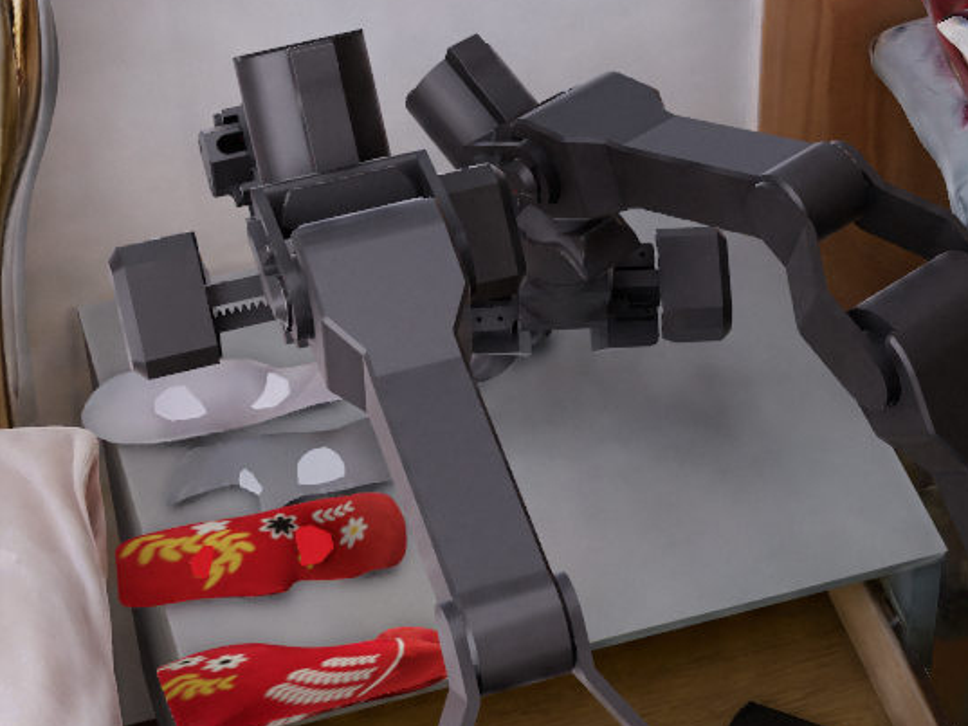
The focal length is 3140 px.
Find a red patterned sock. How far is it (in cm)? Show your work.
Location: (184, 575)
Opposite edges: (117, 581), (405, 526)
Size in pixels = √((405 − 117)² + (581 − 526)²) = 293 px
Physical size ≈ 16.4 cm
Depth = focal length × physical size / size in pixels = 3140 × 16.4 / 293 = 175.8 cm
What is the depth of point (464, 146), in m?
1.622
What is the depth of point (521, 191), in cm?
157.9
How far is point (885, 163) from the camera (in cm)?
199.4
